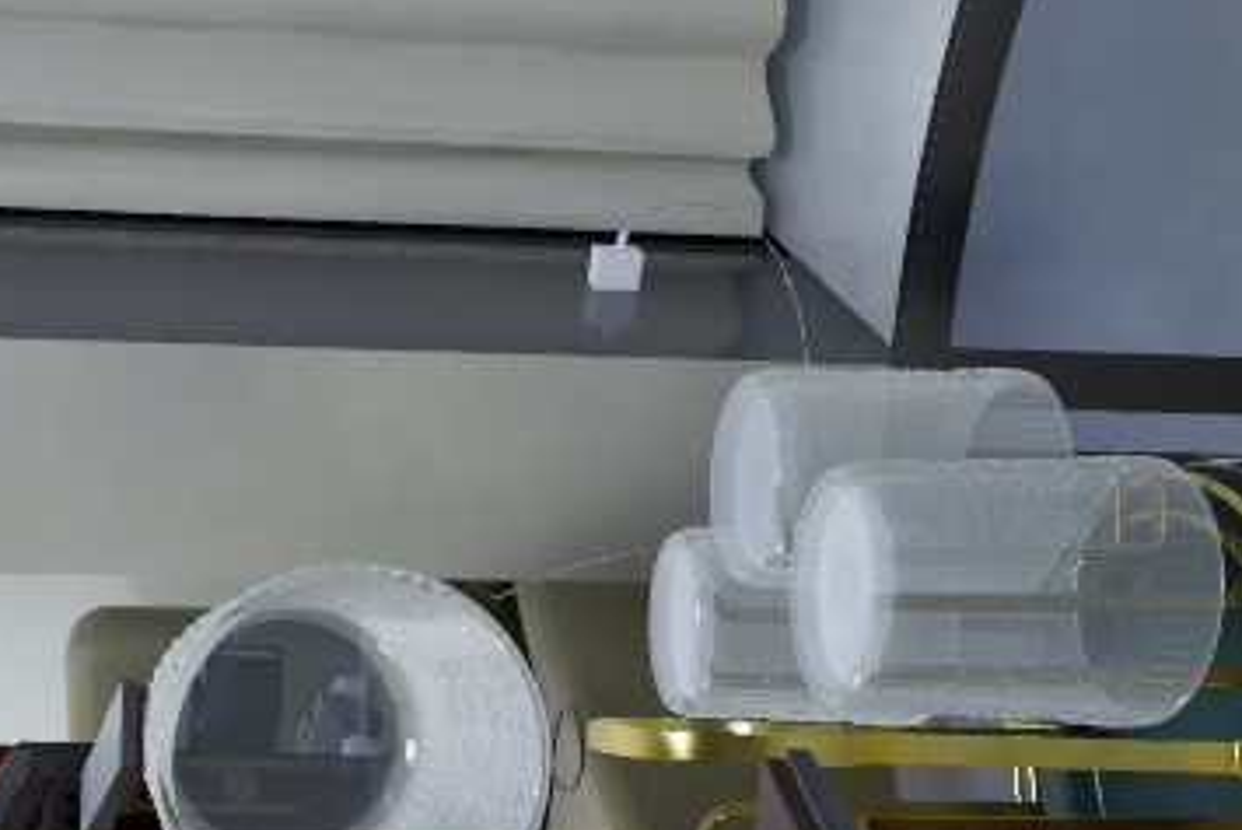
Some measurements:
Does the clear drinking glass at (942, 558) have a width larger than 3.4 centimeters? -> Yes
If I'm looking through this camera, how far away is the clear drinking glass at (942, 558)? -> The camera is 44.0 centimeters from the clear drinking glass at (942, 558).
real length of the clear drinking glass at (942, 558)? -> Around 11.7 centimeters long.
